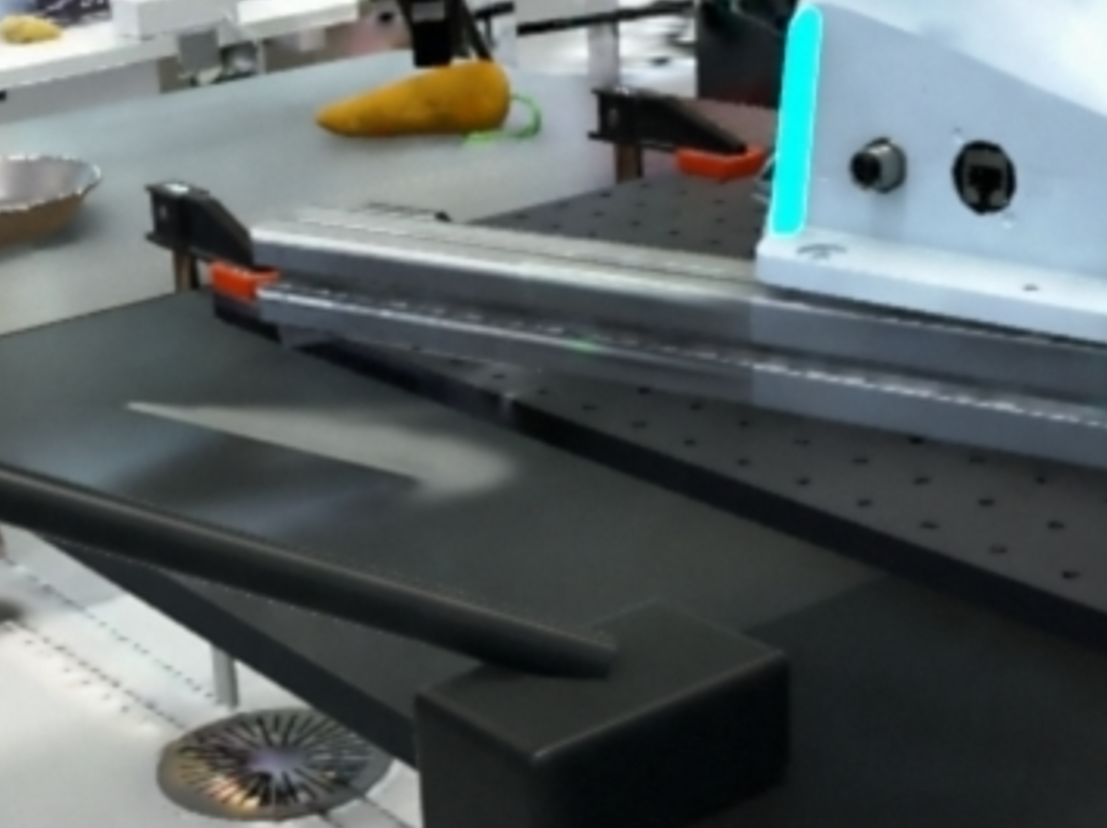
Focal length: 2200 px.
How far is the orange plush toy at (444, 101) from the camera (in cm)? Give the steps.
True size ≈ 11.2 cm
Endpoints: (344, 101), (533, 101)
Apparent size = 533 - 344 = 189 px
Depth = focal length * true size / apparent size = 2200 * 11.2 / 189 = 130.4 cm
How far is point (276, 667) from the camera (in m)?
0.636
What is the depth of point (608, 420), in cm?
74.7
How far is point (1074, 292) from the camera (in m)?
0.654
